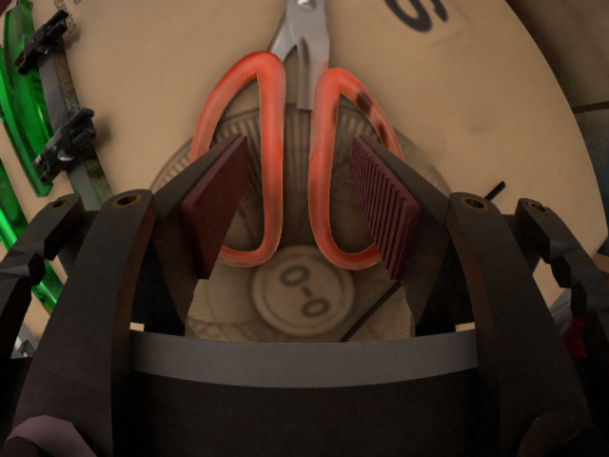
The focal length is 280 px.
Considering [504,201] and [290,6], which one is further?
[504,201]

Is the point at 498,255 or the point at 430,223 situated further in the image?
the point at 430,223

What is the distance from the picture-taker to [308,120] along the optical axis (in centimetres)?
13.1

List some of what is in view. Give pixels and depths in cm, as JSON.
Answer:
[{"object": "black cable tie", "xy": [351, 330], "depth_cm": 14.9}, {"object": "orange scissors", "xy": [307, 36], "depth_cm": 11.6}, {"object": "metal rail", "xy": [71, 127], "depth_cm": 10.4}]

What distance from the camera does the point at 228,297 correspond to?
0.15 metres

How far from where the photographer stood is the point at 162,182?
0.441ft

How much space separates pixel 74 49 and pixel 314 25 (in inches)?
6.31

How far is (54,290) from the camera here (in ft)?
0.44

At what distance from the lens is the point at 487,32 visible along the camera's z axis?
0.397 feet

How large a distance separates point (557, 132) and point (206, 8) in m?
0.24

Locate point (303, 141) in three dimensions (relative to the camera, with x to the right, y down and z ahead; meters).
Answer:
(-0.001, -0.043, 0.133)

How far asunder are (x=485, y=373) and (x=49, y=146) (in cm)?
18.5

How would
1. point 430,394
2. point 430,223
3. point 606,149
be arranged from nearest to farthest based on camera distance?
point 430,394 → point 430,223 → point 606,149

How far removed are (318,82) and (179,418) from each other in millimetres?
133

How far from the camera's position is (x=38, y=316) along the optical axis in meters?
0.15

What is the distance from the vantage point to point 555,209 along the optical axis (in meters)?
0.14

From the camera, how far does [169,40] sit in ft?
0.39

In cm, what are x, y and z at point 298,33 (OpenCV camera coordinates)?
(-0.3, -9.6, 11.5)
